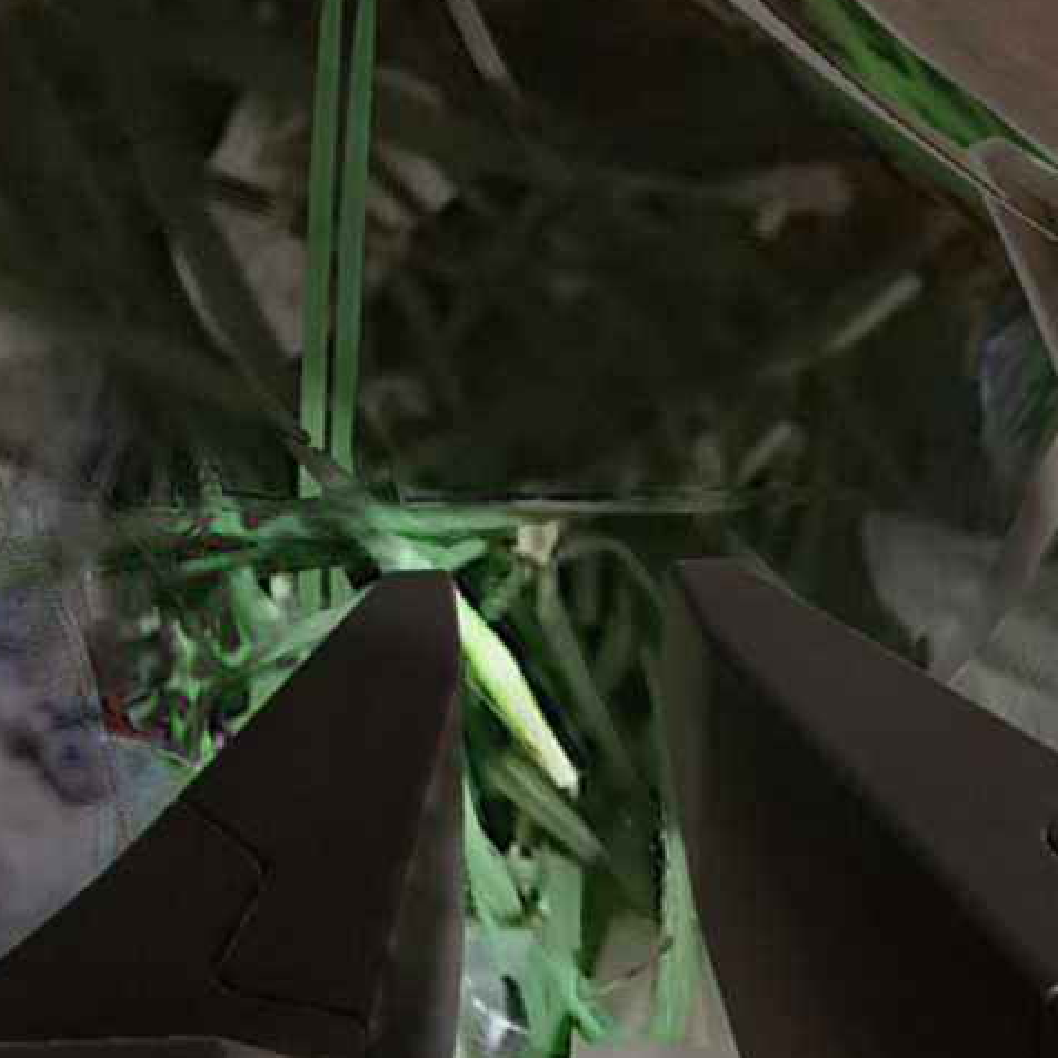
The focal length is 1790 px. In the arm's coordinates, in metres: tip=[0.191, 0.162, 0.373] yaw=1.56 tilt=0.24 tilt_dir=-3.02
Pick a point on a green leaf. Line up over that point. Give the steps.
Green leaf: pixel (316, 312)
Spot straight below the gripper: (467, 254)
Error right in the picture ≈ -0.037 m
Error up in the picture ≈ -0.012 m
Picture right, in the arm's axes = (cos(yaw), sin(yaw)) = (cos(1.56), sin(1.56)) = (0.011, 1.000)
Picture up, in the arm's axes = (-sin(yaw), cos(yaw)) = (-1.000, 0.011)
Move = error right * picture right + error up * picture up = -0.037 * (0.011, 1.000) + (-0.012) * (-1.000, 0.011) = (0.012, -0.037) m
New position = tip + move = (0.191, 0.162) + (0.012, -0.037) = (0.203, 0.125) m
Distance to move = sqrt(0.012^2 + (-0.037)^2) = 0.039 m
Already lined up (within 0.02 m)? 0.039 >= 0.02, so no
